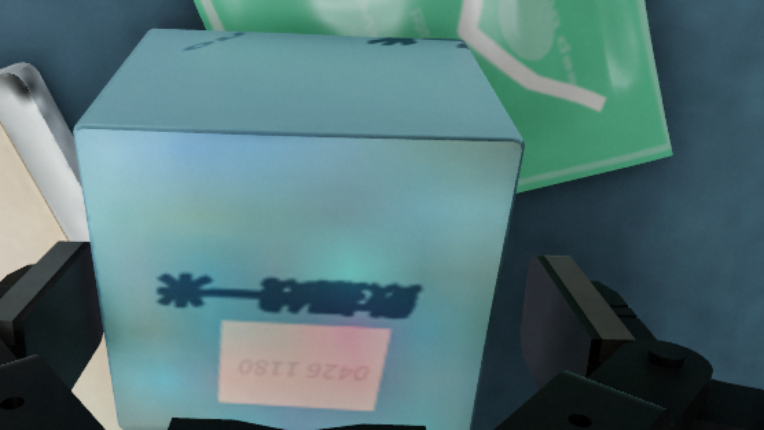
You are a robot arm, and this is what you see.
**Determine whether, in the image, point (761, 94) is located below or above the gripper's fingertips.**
In the image, point (761, 94) is above the gripper's fingertips.

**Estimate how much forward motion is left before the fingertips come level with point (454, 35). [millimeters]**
35 millimeters in the pointing direction.

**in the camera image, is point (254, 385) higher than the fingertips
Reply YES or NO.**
NO.

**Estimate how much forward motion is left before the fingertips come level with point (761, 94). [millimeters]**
47 millimeters in the pointing direction.

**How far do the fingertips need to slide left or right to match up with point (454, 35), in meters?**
It comes to 0.032 meters right.

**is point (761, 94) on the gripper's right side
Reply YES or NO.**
YES

